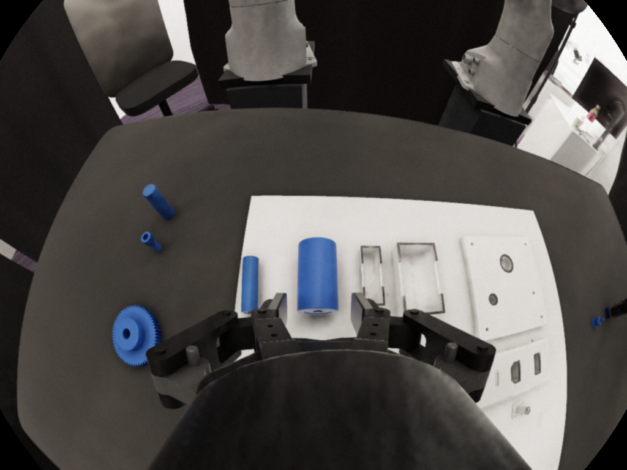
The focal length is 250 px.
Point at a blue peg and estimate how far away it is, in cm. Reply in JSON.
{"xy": [155, 196], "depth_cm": 21.6}
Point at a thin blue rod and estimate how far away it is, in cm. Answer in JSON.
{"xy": [247, 288], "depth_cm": 19.8}
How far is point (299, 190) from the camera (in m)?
0.269
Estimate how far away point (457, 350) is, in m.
0.079
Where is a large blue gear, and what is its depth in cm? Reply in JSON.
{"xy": [138, 325], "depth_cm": 18.1}
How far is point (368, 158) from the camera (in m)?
0.293
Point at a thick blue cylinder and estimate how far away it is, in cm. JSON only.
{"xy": [313, 261], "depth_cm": 19.0}
